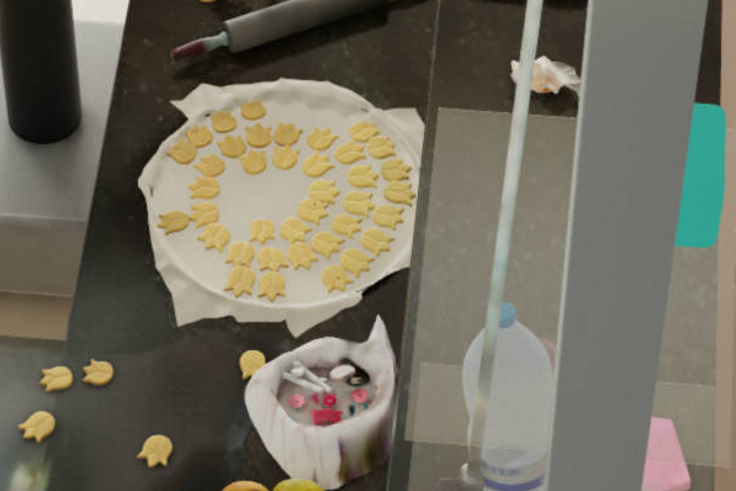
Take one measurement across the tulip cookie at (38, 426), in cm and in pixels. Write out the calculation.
Actual span ~ 5.2 cm
Endpoints: (23, 439), (52, 415)
Span in the image = sqrt((52 - 23)**2 + (439 - 415)**2) = 38 px
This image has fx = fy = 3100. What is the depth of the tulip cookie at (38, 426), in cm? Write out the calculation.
Depth = focal length * actual span / span in the image = 3100 * 5.2 / 38 = 424.2 cm
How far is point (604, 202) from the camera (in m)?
2.959
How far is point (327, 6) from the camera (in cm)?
467.3
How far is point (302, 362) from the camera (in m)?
4.224
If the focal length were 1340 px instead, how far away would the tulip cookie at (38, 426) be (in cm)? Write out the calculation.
Depth = focal length * actual span / span in the image = 1340 * 5.2 / 38 = 183.4 cm
